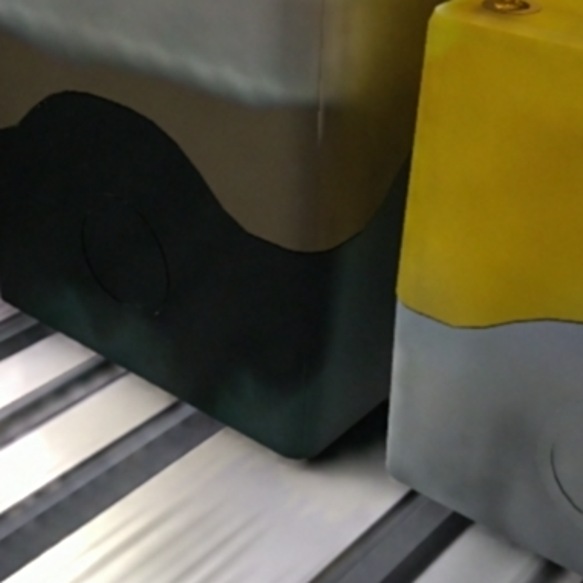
### When you look at this photo, can you tell me which of the two, the point at column 84, row 400 or the point at column 282, row 225, is positioned farther away from the camera that took it?
the point at column 84, row 400

### What's the depth of the point at column 133, row 141 in this frame?
5.9 inches

### Tell me the distance from the viewpoint to the point at column 315, row 415.
6.0 inches

### dist the point at column 282, row 225 to the point at column 84, row 400?
2.1 inches

### Which object lies further away from the lens, the point at column 543, row 312 or the point at column 219, row 340?
the point at column 219, row 340

### Checking: how far is the point at column 429, row 72 from my camera right now?
4.8 inches

